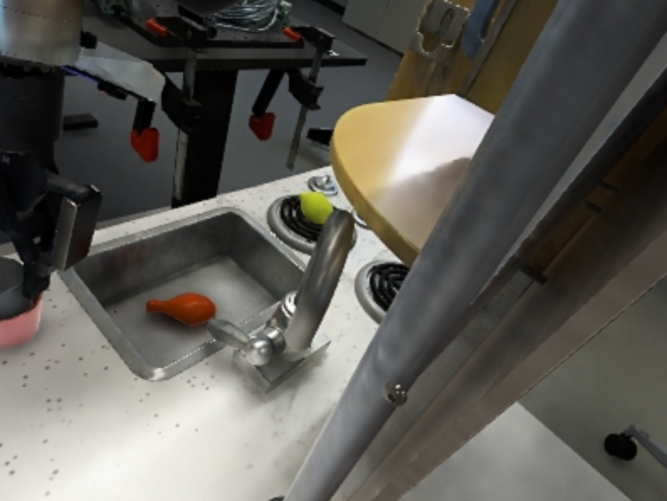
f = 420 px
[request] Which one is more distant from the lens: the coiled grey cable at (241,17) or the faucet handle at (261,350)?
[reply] The coiled grey cable.
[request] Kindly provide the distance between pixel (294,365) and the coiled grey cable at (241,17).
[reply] The distance is about 578 mm.
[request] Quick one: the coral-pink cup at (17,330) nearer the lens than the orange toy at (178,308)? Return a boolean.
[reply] true
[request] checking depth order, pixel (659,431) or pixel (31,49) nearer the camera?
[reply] Pixel (31,49) is closer.
